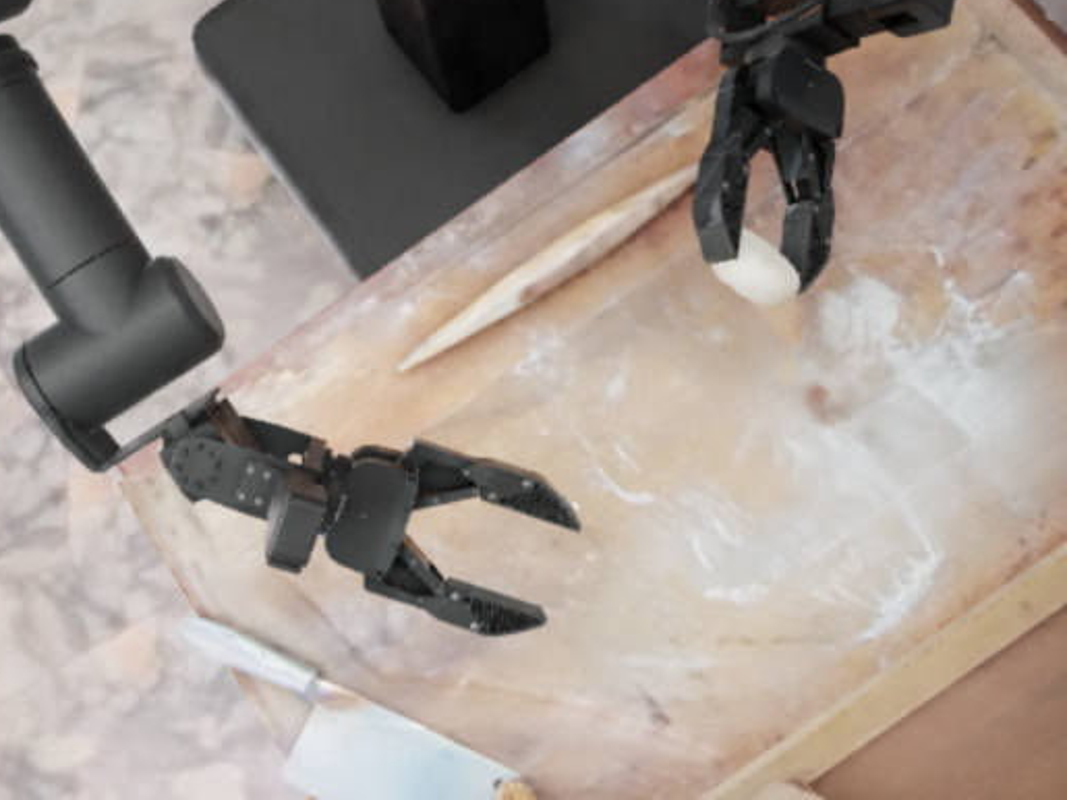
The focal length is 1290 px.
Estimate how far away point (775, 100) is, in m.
0.885
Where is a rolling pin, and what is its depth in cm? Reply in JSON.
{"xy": [622, 224], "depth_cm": 109.0}
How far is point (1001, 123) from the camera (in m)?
1.090
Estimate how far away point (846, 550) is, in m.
1.029
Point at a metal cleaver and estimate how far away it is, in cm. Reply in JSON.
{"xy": [344, 736], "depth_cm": 105.3}
